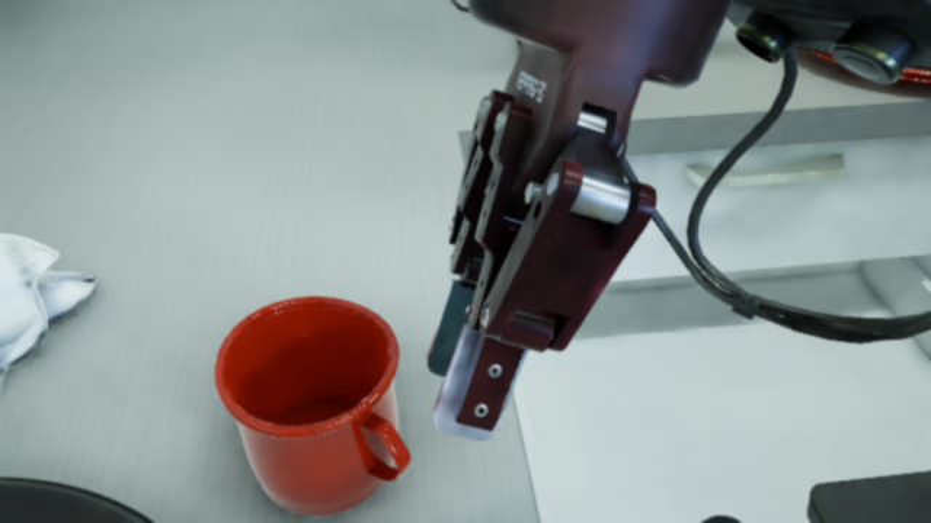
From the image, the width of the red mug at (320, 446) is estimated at 8 cm.
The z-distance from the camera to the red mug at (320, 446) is 35 cm.
